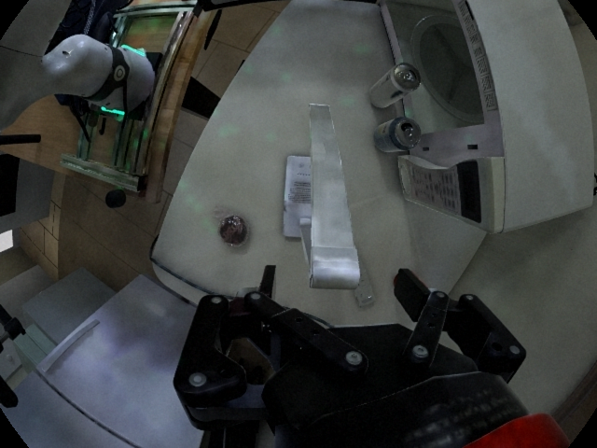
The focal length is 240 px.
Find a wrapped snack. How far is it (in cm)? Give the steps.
Location: (229, 234)
Edges: (222, 241), (235, 213)
Span in the image = sqrt((235 - 222)^2 + (241 - 213)^2) = 31 px
Physical span ≈ 7.1 cm
Depth = focal length * physical span / span in the image = 240 * 7.1 / 31 = 55.0 cm
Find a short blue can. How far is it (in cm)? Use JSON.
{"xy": [395, 136], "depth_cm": 39.4}
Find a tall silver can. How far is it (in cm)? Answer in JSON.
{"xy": [385, 93], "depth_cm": 39.4}
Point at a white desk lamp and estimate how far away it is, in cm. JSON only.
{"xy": [323, 221], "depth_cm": 19.6}
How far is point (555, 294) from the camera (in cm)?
28.3
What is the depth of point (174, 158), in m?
1.227
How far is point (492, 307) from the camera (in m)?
0.444
